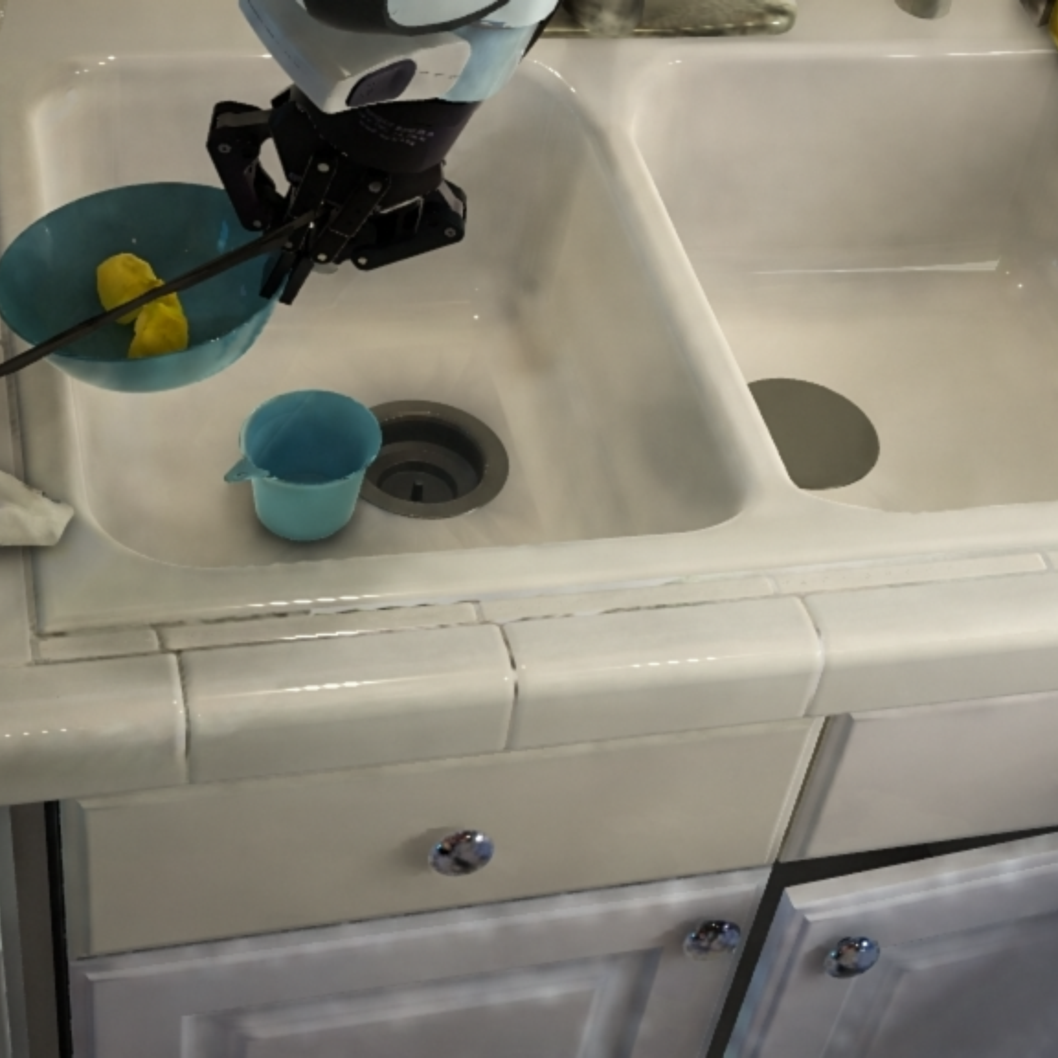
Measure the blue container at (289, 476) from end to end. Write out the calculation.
Real size ≈ 9.5 cm
Edge pixels: (271, 530), (330, 391)
Apparent size = √((330 - 271)² + (530 - 391)²) = 151 px
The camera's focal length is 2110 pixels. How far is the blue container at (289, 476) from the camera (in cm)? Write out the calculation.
Distance = focal length × real size / apparent size = 2110 × 9.5 / 151 = 132.7 cm
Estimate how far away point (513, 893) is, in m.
1.143
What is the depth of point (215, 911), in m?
1.083
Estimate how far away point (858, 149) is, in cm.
150.2
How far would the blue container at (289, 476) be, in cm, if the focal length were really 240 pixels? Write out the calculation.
Distance = focal length × real size / apparent size = 240 × 9.5 / 151 = 15.1 cm
